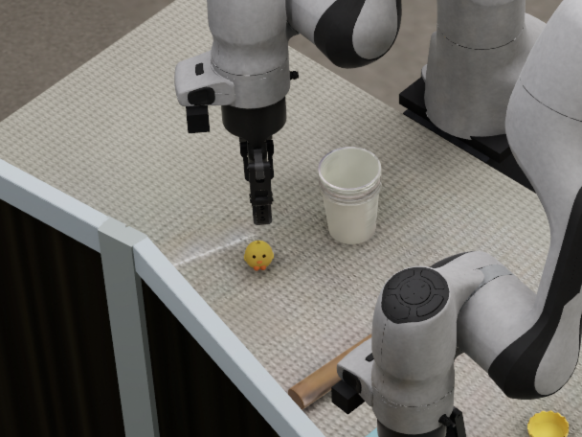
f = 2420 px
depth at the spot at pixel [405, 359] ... 2.46 metres
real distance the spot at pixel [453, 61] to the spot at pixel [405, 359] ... 0.67 metres
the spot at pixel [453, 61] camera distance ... 3.03 metres
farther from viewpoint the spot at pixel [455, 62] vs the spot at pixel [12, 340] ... The spot at pixel [455, 62]
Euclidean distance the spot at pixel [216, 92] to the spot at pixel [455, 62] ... 0.41 metres
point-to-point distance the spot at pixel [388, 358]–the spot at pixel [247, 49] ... 0.43 metres
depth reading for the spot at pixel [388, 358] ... 2.47 metres
